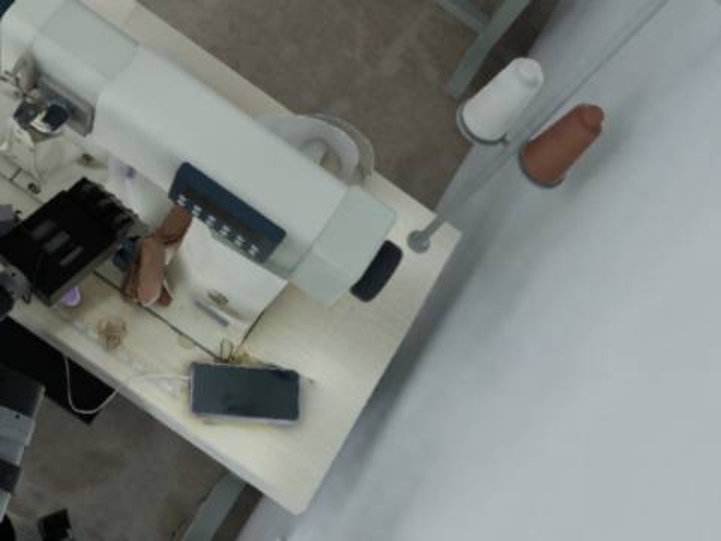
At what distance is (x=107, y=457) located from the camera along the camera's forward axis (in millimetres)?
2239

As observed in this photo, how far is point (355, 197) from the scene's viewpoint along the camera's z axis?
1231 mm

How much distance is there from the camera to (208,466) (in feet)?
7.586

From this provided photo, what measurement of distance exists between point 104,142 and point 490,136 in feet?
1.703

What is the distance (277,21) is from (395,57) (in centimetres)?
34.0

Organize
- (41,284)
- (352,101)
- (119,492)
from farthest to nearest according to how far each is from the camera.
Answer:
(352,101) > (119,492) > (41,284)

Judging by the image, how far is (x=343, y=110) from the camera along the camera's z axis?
2821mm

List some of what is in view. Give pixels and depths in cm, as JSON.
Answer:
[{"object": "brown thread cone", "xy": [574, 131], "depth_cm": 140.1}, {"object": "smartphone", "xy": [254, 401], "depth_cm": 154.4}, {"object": "white thread cone", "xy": [494, 117], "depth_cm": 144.0}]

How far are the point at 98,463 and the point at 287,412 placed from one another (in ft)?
2.709

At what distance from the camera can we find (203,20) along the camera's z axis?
9.088ft

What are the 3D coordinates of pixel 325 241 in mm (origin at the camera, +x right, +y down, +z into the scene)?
(-39, -33, 1205)

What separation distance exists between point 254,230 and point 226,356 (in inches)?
16.38

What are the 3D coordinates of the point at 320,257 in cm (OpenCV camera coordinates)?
(-4.4, -1.4, 120.3)

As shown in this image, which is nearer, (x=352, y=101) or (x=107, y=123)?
(x=107, y=123)

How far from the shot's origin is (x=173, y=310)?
156.7cm

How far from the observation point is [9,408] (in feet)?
2.939

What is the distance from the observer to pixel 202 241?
1.329 meters

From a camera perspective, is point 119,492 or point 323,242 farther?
point 119,492
